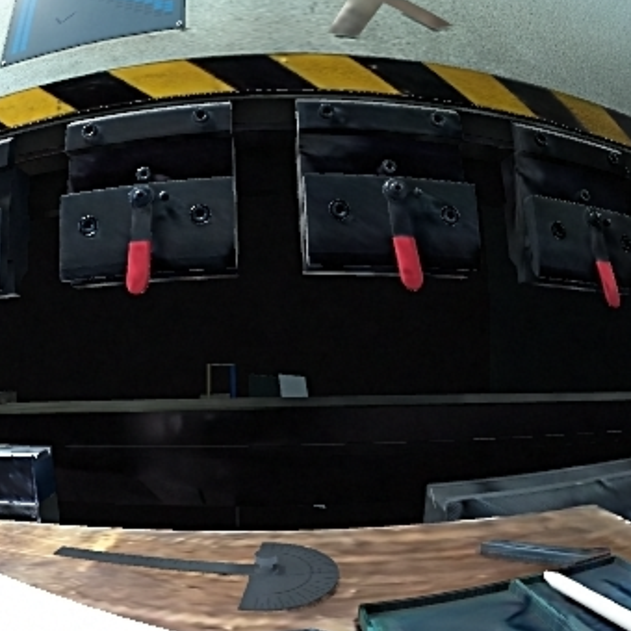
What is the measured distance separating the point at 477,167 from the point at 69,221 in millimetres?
396

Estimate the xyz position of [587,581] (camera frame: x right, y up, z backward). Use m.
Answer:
(0.176, -0.147, -0.208)

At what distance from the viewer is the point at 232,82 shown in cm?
37.5

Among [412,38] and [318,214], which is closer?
[318,214]

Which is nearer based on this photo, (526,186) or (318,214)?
(318,214)

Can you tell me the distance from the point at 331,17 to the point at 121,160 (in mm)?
252

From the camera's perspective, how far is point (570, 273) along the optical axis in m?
0.392

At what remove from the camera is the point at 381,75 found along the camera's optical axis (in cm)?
39.1

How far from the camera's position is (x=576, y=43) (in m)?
0.431

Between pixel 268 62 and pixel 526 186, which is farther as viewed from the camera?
pixel 526 186

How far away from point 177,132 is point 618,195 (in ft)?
1.515

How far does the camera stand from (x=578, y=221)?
0.397m

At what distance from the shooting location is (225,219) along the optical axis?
0.356m

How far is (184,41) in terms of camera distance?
0.375 metres

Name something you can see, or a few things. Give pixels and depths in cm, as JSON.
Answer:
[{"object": "protractor", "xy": [286, 581], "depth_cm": 23.0}]

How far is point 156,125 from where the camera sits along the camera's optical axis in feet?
1.185

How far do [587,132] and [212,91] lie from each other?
1.278 ft

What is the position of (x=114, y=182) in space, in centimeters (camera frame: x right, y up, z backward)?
(-17.2, 12.5, -36.5)
